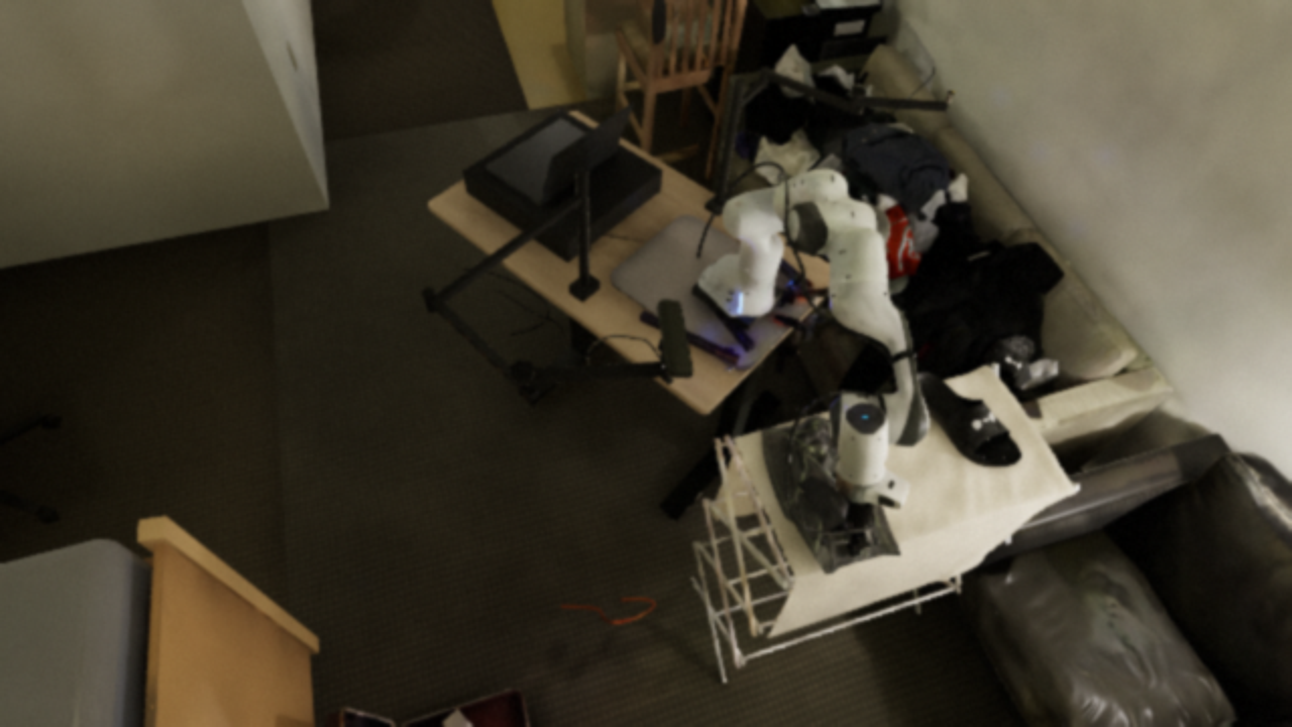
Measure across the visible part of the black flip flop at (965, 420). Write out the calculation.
True size: about 28.3 cm
Opposite edges: (924, 371), (1004, 466)
Size in pixels = sqrt((1004 - 924)^2 + (466 - 371)^2) = 124 px
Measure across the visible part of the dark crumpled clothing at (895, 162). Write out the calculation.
True size: about 26.4 cm
Opposite edges: (874, 185), (921, 135)
Size in pixels = sqrt((921 - 874)^2 + (185 - 135)^2) = 69 px
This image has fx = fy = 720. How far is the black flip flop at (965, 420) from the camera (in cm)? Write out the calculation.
Distance from the camera = focal length * true size / size in pixels = 720 * 28.3 / 124 = 164.3 cm
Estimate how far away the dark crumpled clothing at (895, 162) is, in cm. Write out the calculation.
Distance from the camera = focal length * true size / size in pixels = 720 * 26.4 / 69 = 275.5 cm
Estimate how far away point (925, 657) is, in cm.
240.4
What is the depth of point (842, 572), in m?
1.571
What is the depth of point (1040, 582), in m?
2.135
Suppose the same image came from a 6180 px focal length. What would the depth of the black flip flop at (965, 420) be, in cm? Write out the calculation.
Distance from the camera = focal length * true size / size in pixels = 6180 * 28.3 / 124 = 1410.4 cm
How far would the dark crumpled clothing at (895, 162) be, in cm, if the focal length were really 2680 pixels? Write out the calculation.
Distance from the camera = focal length * true size / size in pixels = 2680 * 26.4 / 69 = 1025.4 cm
